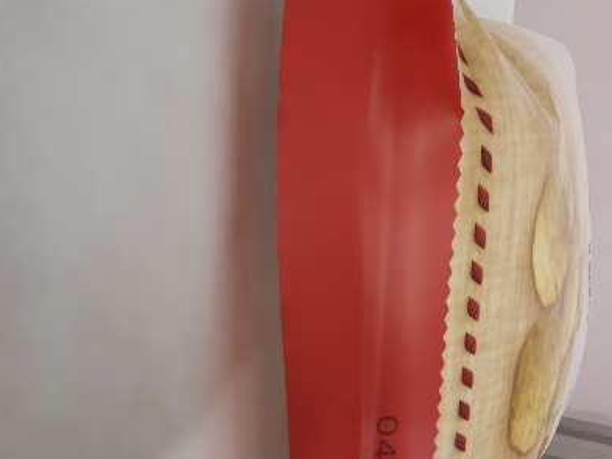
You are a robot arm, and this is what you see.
Question: What's the 3D distance the red chips bag at pixel column 480, row 178 to the point at column 377, row 212 in millimeters? Tell me briefly.
Answer: 21 mm or so.

Question: What is the distance between the camera and the red chips bag at pixel column 480, row 178 in millimeters? Tell me briefly.
Answer: 124 mm from the camera.

Question: camera to the point at column 348, row 207 distance pls
[millimeters] Answer in a sentence.
Answer: The point at column 348, row 207 sits about 117 mm away.

Question: So how far away from us is the point at column 390, row 22 in this picture in millimeters? Answer in a sentence.
Answer: It's about 117 mm away.

